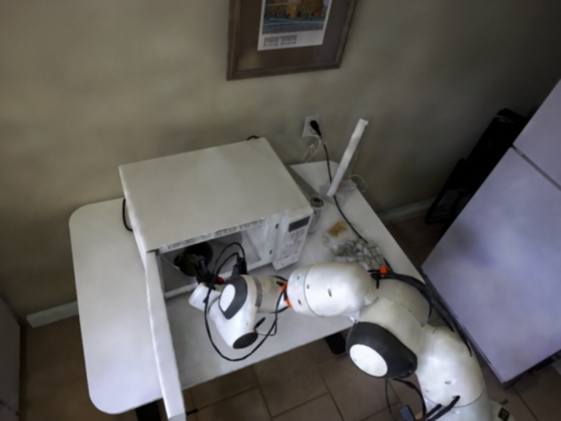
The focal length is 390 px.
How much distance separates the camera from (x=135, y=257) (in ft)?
4.56

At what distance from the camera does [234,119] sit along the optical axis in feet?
4.99

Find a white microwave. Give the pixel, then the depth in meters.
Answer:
(155, 203), 1.168 meters

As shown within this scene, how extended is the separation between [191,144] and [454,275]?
5.188 feet

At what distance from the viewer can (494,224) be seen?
6.066 feet

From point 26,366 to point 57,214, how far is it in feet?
2.70

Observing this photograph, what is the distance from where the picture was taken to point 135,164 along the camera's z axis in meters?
1.26

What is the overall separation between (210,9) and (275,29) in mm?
226

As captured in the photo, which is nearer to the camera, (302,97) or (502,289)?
(302,97)

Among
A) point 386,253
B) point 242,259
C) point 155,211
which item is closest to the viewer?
point 242,259

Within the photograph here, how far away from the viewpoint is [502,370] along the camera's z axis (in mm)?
1989

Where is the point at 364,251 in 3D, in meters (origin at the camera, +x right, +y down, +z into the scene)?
(0.323, 0.155, 1.494)

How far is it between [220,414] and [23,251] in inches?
43.25

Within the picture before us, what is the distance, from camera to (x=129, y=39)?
113.7cm

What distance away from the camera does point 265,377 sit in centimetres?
191.4

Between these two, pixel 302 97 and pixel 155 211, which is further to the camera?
pixel 302 97

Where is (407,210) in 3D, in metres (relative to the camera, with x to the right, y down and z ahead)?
(0.898, -0.003, 2.748)

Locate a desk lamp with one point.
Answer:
(350, 153)

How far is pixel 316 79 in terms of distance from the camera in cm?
154.8
